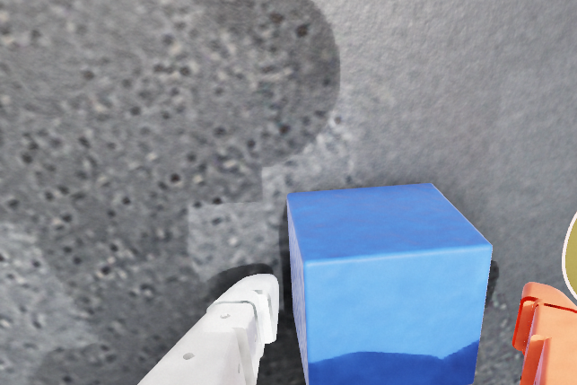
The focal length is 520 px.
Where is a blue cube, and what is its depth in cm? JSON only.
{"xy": [399, 294], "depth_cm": 8.1}
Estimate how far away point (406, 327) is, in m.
0.084
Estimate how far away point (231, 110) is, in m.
0.092
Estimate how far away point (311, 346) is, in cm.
8.2
